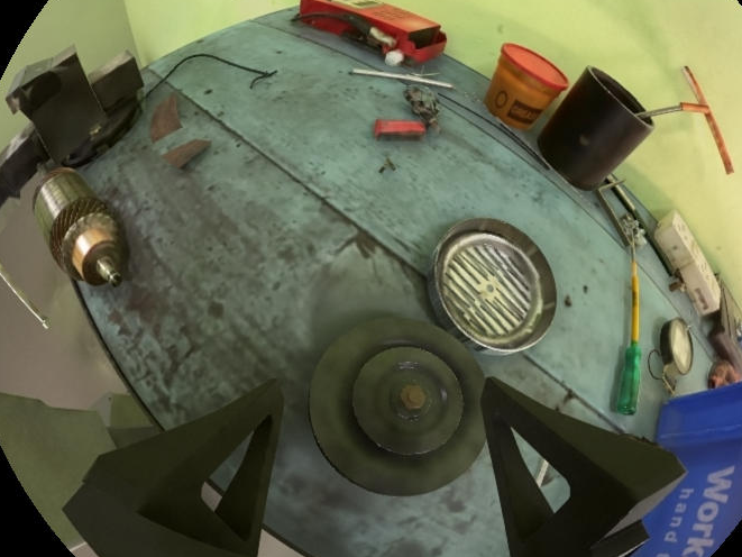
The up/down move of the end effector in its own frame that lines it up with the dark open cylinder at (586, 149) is 11.6cm up.
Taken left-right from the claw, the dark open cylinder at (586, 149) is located 25.2cm right.
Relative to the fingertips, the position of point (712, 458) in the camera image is lower.
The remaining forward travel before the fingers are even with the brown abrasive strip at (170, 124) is 22.3cm.
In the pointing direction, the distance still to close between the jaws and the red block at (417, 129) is 24.4cm.
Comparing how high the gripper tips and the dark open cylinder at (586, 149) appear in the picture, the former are lower.
